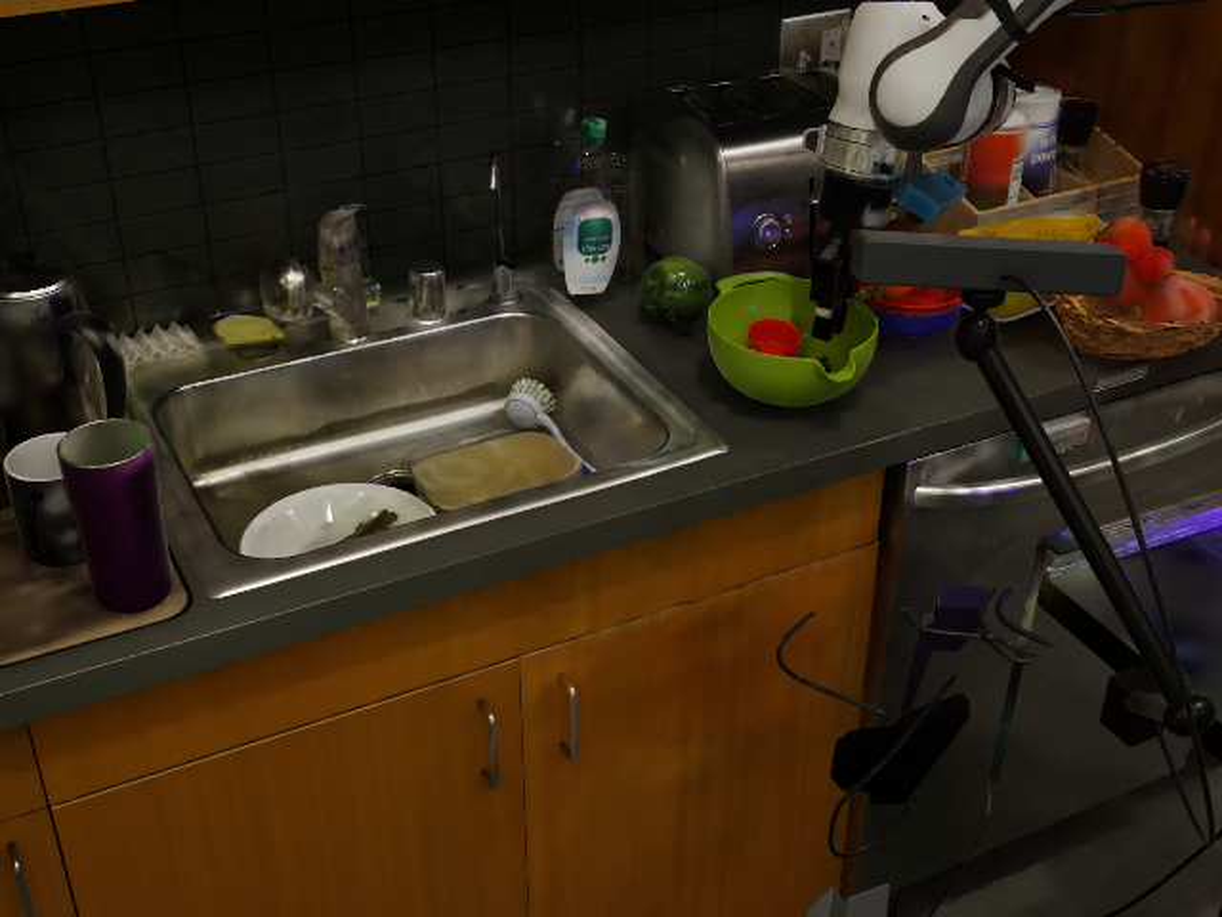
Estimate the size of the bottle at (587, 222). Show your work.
Real span ≈ 20.3 cm
Edge pixels: (580, 307), (594, 145)
Span in pixels = √((594 - 580)² + (307 - 145)²) = 163 px
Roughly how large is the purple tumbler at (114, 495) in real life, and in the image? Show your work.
Real span ≈ 17.3 cm
Edge pixels: (99, 420), (138, 613)
Span in pixels = √((138 - 99)² + (613 - 420)²) = 197 px
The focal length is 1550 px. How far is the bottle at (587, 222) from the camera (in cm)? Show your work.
Distance = focal length · real span / span in pixels = 1550 · 20.3 / 163 = 193.0 cm
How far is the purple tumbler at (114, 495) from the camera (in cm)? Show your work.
Distance = focal length · real span / span in pixels = 1550 · 17.3 / 197 = 136.1 cm
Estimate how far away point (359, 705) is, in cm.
152.6
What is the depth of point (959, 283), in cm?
100.5
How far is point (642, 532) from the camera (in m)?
1.552
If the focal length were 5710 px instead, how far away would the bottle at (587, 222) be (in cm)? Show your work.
Distance = focal length · real span / span in pixels = 5710 · 20.3 / 163 = 711.1 cm
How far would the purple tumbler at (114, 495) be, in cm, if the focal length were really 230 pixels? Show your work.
Distance = focal length · real span / span in pixels = 230 · 17.3 / 197 = 20.2 cm
